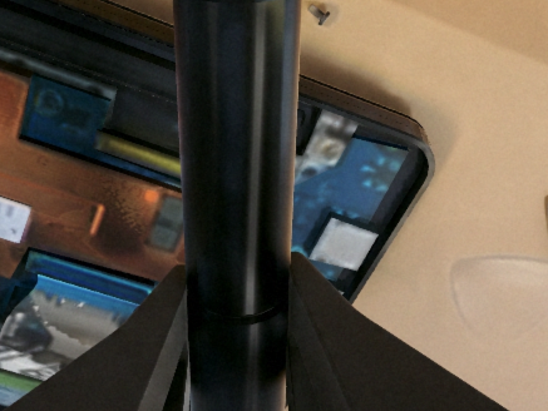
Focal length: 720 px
Quick one: depth of the spot at column 153, row 171?
Options: 13 centimeters | 18 centimeters
18 centimeters
In this picture, how far from the camera is the black precision screwdriver near column 241, row 176?
Options: 11 centimeters | 2 centimeters | 1 centimeter | 5 centimeters
11 centimeters
Checking: how far is the spot at column 291, row 358 from my camera right now?
Options: 55 centimeters | 13 centimeters | 113 centimeters | 26 centimeters
13 centimeters
Tell me the distance from the viewpoint to the spot at column 276, row 296.
Options: 8 centimeters | 12 centimeters
12 centimeters
Camera-to-spot at column 251, row 125 range?
Options: 16 centimeters | 10 centimeters
10 centimeters
Is the spot at column 126, row 384 in front of the spot at column 295, row 223, as seen from the camera?
Options: No | Yes
Yes
Estimate the camera's range to the spot at column 302, row 326.
Options: 5 centimeters | 11 centimeters
11 centimeters
